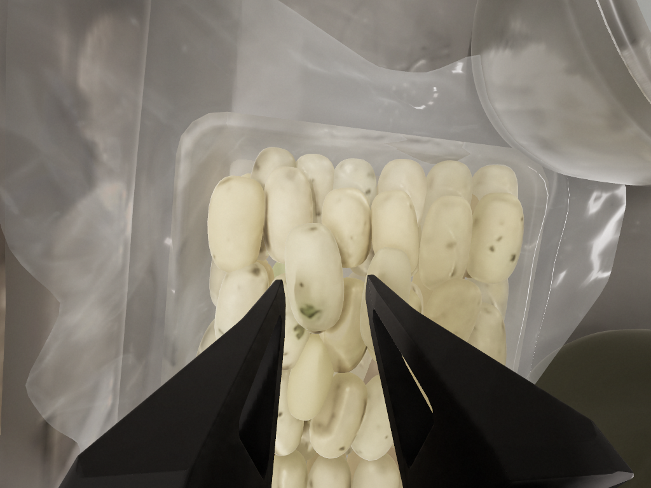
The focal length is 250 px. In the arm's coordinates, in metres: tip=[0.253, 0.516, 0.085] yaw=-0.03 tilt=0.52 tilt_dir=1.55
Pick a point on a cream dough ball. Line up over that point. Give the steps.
Cream dough ball: at (304, 248)
Going straight down, the gripper lands at: (324, 281)
Offset right in the image ~ -0.009 m
Offset up in the image ~ 0.017 m
Image right, in the arm's axes = (cos(yaw), sin(yaw)) = (cos(-0.03), sin(-0.03)) = (1.000, -0.030)
Image up, in the arm's axes = (-sin(yaw), cos(yaw)) = (0.030, 1.000)
Move = offset right * image right + offset up * image up = -0.009 * (1.000, -0.030) + 0.017 * (0.030, 1.000) = (-0.008, 0.017) m
Target = tip + move = (0.253, 0.516) + (-0.008, 0.017) = (0.245, 0.533) m
Length of the move = sqrt((-0.008)**2 + 0.017**2) = 0.019 m
Lined up before moving (within 0.02 m)? 0.019 < 0.02, so yes
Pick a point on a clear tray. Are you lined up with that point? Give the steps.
Clear tray: at (423, 147)
Going straight down, the gripper lands at: (324, 281)
Offset right in the image ~ 0.073 m
Offset up in the image ~ 0.077 m
Image right, in the arm's axes = (cos(yaw), sin(yaw)) = (cos(-0.03), sin(-0.03)) = (1.000, -0.030)
Image up, in the arm's axes = (-sin(yaw), cos(yaw)) = (0.030, 1.000)
Move = offset right * image right + offset up * image up = 0.073 * (1.000, -0.030) + 0.077 * (0.030, 1.000) = (0.075, 0.075) m
Target = tip + move = (0.253, 0.516) + (0.075, 0.075) = (0.328, 0.591) m
Length of the move = sqrt(0.075**2 + 0.075**2) = 0.106 m
Lined up (within 0.02 m)? 0.106 >= 0.02, so no
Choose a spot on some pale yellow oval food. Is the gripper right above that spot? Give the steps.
Pale yellow oval food: at (501, 254)
Going straight down, the gripper lands at: (324, 281)
Offset right in the image ~ 0.109 m
Offset up in the image ~ 0.004 m
Image right, in the arm's axes = (cos(yaw), sin(yaw)) = (cos(-0.03), sin(-0.03)) = (1.000, -0.030)
Image up, in the arm's axes = (-sin(yaw), cos(yaw)) = (0.030, 1.000)
Move = offset right * image right + offset up * image up = 0.109 * (1.000, -0.030) + 0.004 * (0.030, 1.000) = (0.109, 0.001) m
Target = tip + move = (0.253, 0.516) + (0.109, 0.001) = (0.362, 0.517) m
Length of the move = sqrt(0.109**2 + 0.001**2) = 0.109 m
Lined up (within 0.02 m)? 0.109 >= 0.02, so no
